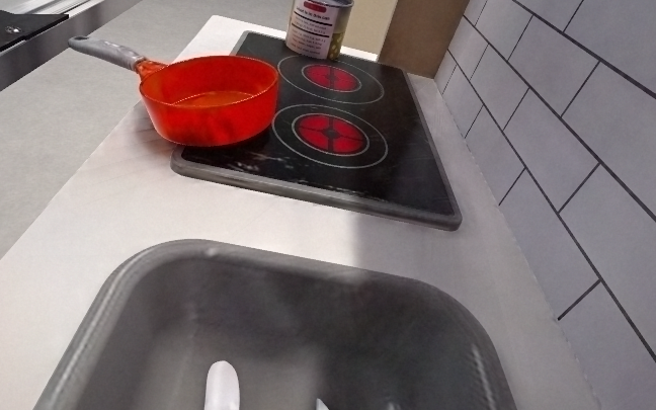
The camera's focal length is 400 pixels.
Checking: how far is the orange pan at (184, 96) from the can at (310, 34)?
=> 17.5cm
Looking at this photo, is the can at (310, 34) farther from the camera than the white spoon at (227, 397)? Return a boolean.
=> true
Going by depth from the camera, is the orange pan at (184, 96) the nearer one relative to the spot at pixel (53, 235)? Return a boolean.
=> false
